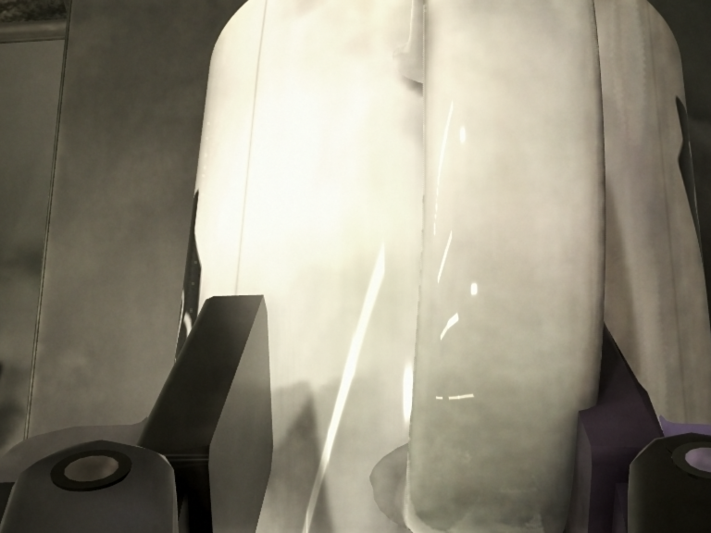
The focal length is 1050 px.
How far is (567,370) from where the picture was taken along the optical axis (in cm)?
9.1

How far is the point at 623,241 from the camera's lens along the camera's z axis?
0.14m

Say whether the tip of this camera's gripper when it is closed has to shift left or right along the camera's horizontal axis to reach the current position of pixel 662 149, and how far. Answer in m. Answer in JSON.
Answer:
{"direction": "right", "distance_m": 0.040}

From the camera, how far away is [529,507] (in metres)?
0.10

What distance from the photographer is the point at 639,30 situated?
16.1 cm

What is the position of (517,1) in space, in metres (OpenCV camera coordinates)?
(0.015, -0.025, 0.098)

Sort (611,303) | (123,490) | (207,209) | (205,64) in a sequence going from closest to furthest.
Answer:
1. (123,490)
2. (611,303)
3. (207,209)
4. (205,64)

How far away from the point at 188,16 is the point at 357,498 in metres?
0.17

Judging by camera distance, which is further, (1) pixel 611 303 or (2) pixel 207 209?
(2) pixel 207 209

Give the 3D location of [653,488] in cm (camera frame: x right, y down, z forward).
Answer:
(2.1, 1.6, 7.4)

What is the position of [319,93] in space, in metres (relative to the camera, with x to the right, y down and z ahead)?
(-0.005, -0.025, 0.150)

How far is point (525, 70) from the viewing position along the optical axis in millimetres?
94

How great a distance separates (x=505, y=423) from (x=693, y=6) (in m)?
0.19

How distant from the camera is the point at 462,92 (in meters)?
0.09

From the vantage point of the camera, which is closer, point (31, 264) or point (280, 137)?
point (280, 137)

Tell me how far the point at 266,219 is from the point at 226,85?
0.03m

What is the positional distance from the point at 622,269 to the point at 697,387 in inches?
0.80

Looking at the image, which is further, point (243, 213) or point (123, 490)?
point (243, 213)

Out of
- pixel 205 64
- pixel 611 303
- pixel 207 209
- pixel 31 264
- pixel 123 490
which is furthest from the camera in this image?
pixel 31 264

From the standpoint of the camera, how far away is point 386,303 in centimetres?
13.3

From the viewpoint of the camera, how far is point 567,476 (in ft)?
0.31

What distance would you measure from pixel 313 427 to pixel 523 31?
5.7 cm

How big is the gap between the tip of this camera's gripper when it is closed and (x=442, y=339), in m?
0.04

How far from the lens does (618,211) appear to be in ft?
0.47

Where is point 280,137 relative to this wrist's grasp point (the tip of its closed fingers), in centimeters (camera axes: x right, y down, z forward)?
(-1.6, -3.2, 2.6)

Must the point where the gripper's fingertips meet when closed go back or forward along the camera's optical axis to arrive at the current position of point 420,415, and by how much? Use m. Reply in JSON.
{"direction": "back", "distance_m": 0.032}

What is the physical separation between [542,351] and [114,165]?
0.17 meters
